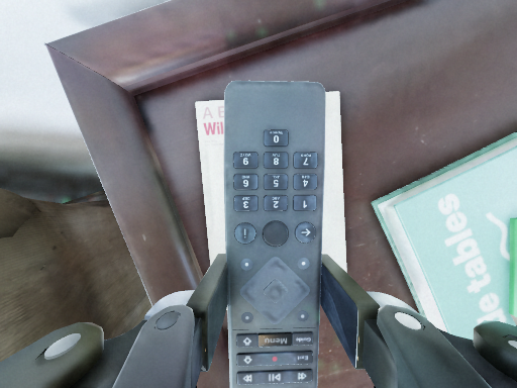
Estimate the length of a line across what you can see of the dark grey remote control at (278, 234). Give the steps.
Physical size ≈ 4.4 cm
Endpoints: (225, 233), (322, 235)
Apparent size = sqrt((322 - 225)^2 + (235 - 233)^2) = 97 px
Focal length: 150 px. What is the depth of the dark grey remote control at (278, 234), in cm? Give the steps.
Depth = focal length * physical size / apparent size = 150 * 4.4 / 97 = 6.8 cm
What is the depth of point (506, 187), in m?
0.117
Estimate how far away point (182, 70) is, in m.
0.125
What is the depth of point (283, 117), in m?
0.064
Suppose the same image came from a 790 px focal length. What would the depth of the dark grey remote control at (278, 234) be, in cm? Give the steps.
Depth = focal length * physical size / apparent size = 790 * 4.4 / 97 = 35.8 cm
